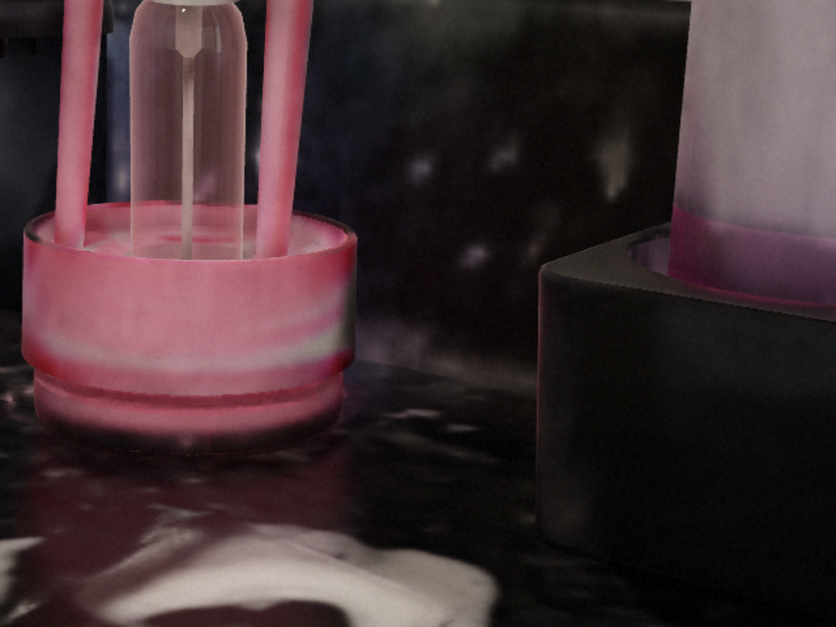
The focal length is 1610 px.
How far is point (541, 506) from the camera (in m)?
0.352
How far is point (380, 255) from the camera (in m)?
0.489
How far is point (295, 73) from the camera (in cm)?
41.4
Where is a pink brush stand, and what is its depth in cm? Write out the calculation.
Pixel: (212, 365)
Endpoints: (22, 325), (355, 332)
Apparent size = √((355 − 22)² + (332 − 325)²) = 333 px
Actual size ≈ 8.5 cm
Distance = focal length × actual size ÷ apparent size = 1610 × 8.5 ÷ 333 = 41.1 cm
